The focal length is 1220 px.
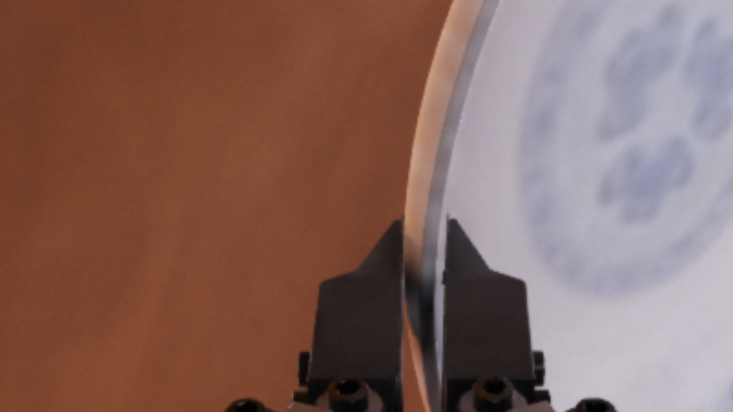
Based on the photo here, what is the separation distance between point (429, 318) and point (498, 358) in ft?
0.093

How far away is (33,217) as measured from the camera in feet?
0.826

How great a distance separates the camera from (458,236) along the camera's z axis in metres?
0.209

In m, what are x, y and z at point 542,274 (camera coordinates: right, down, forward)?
(0.038, 0.015, 0.263)

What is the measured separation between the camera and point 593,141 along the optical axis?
10.17 inches

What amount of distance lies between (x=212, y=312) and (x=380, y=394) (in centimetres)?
13.0

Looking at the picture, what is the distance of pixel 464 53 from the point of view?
0.181m

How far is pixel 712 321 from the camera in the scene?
308 mm

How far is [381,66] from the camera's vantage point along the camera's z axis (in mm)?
295

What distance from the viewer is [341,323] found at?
6.99 inches

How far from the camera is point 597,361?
0.285m

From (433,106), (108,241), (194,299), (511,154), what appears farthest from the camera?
(194,299)

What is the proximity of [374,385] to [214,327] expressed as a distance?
0.436ft

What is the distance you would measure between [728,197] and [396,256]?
132mm

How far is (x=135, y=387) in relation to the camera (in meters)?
0.285

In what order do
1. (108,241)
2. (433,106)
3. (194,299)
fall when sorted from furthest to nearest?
(194,299)
(108,241)
(433,106)

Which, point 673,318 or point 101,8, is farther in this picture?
point 673,318

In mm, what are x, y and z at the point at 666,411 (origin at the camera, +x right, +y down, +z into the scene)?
(74, 50, 298)

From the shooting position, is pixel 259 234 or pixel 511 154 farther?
pixel 259 234

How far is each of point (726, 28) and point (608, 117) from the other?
0.132ft

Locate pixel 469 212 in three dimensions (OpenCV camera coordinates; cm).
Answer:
(2.0, 0.1, 23.8)

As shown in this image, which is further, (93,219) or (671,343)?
(671,343)

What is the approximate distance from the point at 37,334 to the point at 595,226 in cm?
12.3
